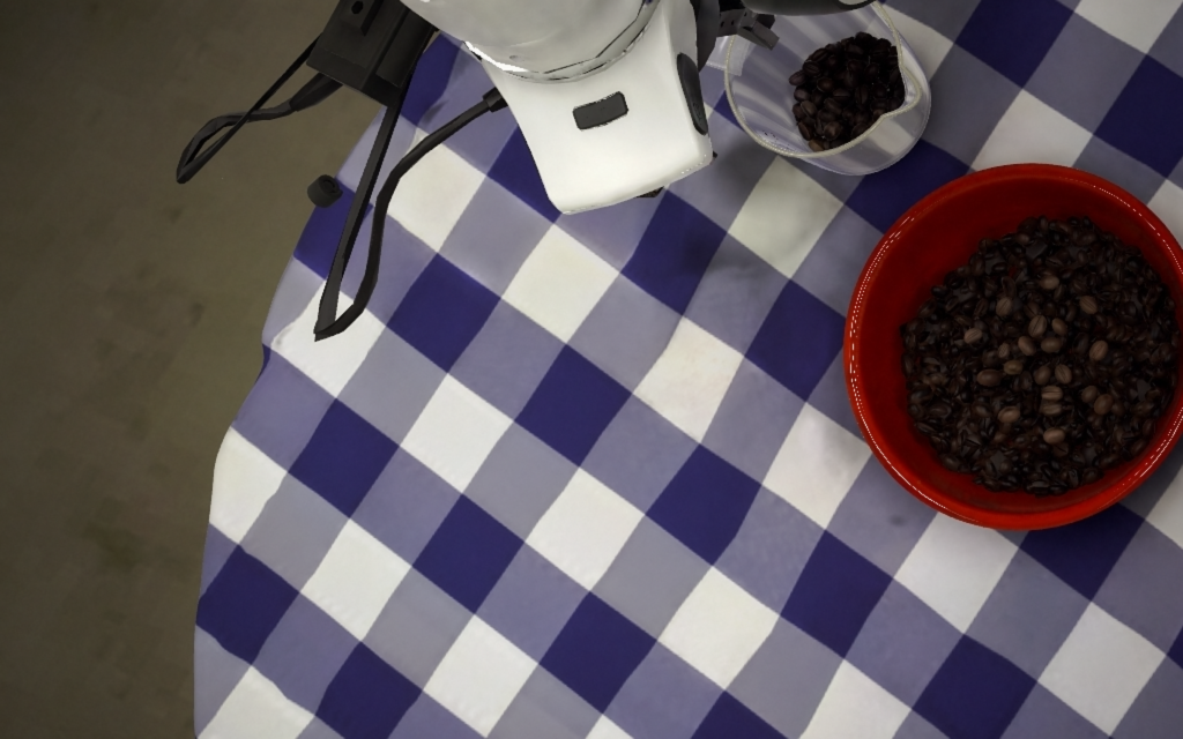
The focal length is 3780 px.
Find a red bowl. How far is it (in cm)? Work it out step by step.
Position in the image: (936, 244)
Opposite edges: (1013, 163), (1013, 530)
Span in the image = 530 - 163 = 367 px
True span ≈ 16.3 cm
Depth = focal length × true span / span in the image = 3780 × 16.3 / 367 = 167.9 cm
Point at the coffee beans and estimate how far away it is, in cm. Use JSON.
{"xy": [1010, 289], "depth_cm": 170.3}
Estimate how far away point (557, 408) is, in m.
1.797
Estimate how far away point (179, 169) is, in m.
1.553
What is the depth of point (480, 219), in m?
1.825
